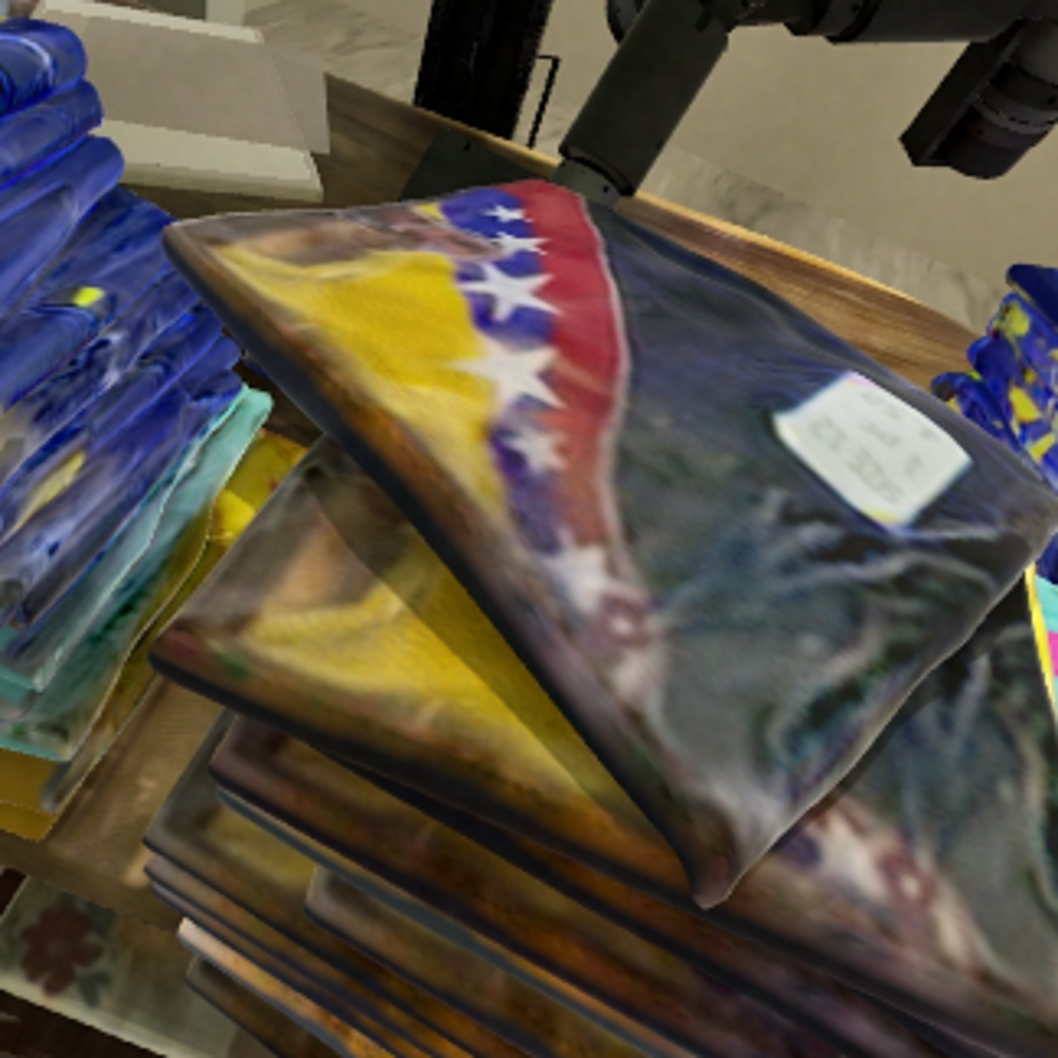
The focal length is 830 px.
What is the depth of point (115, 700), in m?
0.322
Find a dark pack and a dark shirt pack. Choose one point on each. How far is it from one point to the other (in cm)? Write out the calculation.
Dark pack: pixel (987, 801), depth ≈ 18.4 cm
Dark shirt pack: pixel (752, 1053), depth ≈ 18.0 cm
Difference across the image ≈ 7.5 cm
Depth difference = 18.4 - 18.0 = 0.4 cm
Distance = √(difference across the image² + depth difference²) = √(7.5² + 0.4²) = 7.5 cm
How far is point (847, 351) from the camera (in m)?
0.280
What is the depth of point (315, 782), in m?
0.203
